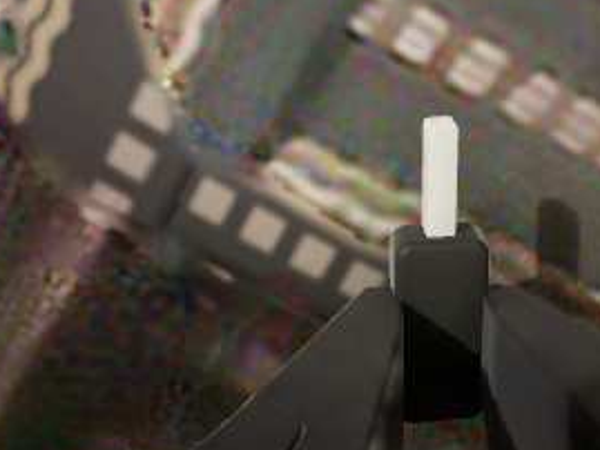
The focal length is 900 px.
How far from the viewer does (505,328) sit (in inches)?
3.55

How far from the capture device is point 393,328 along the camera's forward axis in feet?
0.298

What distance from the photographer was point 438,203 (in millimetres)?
100

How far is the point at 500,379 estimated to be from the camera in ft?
0.303

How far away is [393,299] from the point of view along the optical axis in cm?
10.1

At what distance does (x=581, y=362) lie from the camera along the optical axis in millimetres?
79

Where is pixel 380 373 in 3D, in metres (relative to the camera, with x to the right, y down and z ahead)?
(0.007, 0.013, 0.079)

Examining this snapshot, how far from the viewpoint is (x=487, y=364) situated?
10.0 centimetres

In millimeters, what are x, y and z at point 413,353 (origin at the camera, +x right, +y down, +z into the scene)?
(13, 15, 105)

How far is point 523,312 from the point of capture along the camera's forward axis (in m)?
0.094

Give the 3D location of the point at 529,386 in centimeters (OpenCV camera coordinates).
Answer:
(2.1, 1.5, 8.2)

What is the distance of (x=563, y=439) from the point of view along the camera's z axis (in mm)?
74
